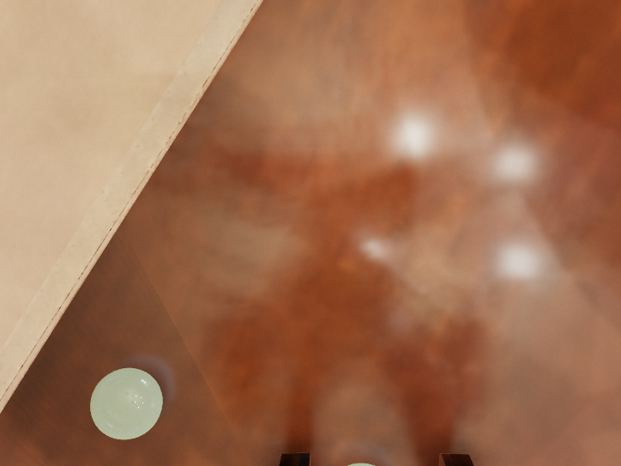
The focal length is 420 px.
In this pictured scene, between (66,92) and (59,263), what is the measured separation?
40mm

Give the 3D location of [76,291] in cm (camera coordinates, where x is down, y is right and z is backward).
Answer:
(1.4, -5.7, -10.5)

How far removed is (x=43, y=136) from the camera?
0.325 ft

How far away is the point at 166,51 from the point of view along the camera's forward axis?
0.095m

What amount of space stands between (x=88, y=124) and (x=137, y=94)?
0.52 inches

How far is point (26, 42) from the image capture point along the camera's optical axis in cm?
9.6

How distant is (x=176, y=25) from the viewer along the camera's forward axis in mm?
94

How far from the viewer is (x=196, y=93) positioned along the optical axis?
96 mm

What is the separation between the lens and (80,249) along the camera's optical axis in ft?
0.336

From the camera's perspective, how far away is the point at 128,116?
0.320 feet

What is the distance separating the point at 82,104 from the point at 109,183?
0.062 ft

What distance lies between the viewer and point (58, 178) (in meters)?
0.101

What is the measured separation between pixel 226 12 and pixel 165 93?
0.023 metres

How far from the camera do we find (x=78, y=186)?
10.1cm

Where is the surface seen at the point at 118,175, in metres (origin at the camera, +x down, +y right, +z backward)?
(-0.014, -0.045, -0.099)

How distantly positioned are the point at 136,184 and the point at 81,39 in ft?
0.113

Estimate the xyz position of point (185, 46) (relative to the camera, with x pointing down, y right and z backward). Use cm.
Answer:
(-4.2, -2.8, -9.5)
